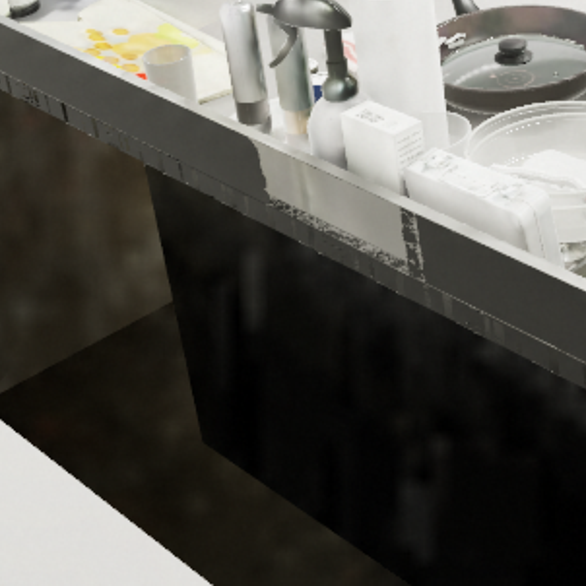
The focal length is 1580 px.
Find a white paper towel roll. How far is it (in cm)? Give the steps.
Position in the image: (385, 43)
Endpoints: (355, 48), (438, 38)
Span in the image = sqrt((438 - 355)^2 + (48 - 38)^2) = 84 px
Actual span: about 10.9 cm
Depth = focal length * actual span / span in the image = 1580 * 10.9 / 84 = 205.0 cm
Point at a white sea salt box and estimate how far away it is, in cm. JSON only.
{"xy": [371, 130], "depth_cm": 194.7}
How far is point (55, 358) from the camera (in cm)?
344.3
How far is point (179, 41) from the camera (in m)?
2.627
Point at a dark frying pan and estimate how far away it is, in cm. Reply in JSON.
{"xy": [517, 16], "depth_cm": 253.9}
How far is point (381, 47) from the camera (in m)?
2.053
